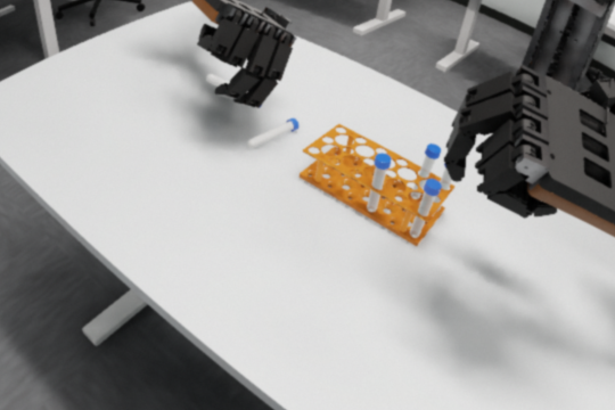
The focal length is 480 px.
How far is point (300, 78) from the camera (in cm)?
92.3
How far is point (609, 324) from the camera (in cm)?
58.6
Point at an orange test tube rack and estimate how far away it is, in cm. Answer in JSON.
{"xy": [410, 205], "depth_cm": 62.5}
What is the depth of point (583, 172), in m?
0.353
